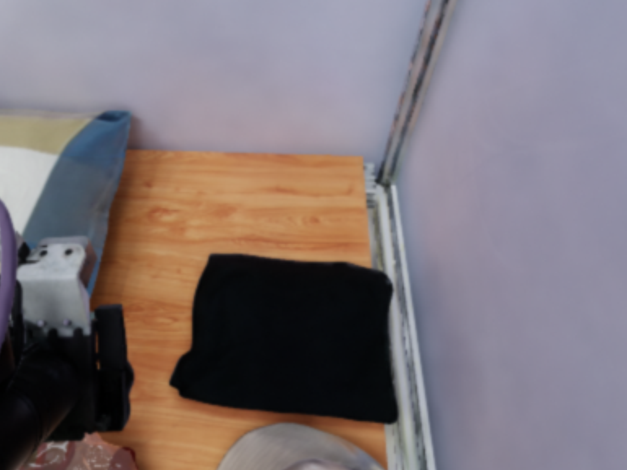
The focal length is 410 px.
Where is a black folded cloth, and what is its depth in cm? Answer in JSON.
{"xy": [259, 314], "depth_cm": 59.5}
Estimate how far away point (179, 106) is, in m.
0.724
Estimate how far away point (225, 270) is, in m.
0.641
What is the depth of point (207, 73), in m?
0.664
